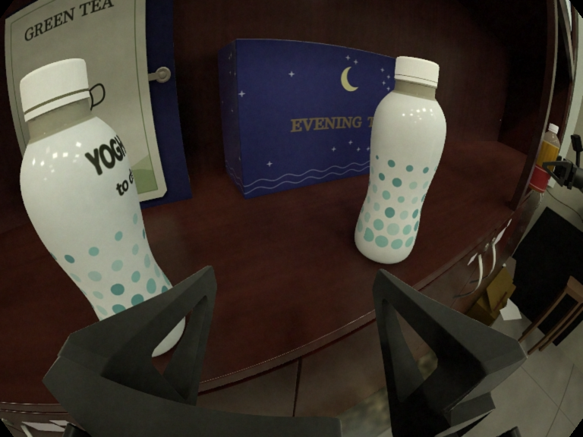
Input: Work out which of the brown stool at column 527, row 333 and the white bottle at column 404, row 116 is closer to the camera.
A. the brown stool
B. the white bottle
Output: B.
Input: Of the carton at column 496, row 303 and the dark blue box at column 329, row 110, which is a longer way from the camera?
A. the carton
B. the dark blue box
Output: A.
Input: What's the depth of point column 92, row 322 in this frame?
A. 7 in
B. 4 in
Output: A.
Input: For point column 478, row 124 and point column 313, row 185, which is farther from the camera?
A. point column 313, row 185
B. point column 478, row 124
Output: B.
